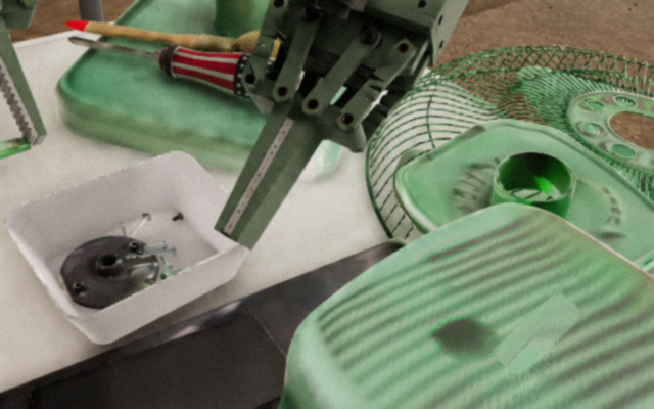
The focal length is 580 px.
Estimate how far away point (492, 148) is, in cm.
36.6
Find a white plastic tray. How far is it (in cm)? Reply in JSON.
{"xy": [103, 199], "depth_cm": 33.7}
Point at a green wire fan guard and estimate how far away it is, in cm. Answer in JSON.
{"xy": [607, 140], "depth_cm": 38.3}
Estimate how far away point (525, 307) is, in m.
0.15
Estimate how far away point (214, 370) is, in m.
0.27
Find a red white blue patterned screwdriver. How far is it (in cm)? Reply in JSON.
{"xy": [195, 62], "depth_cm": 41.9}
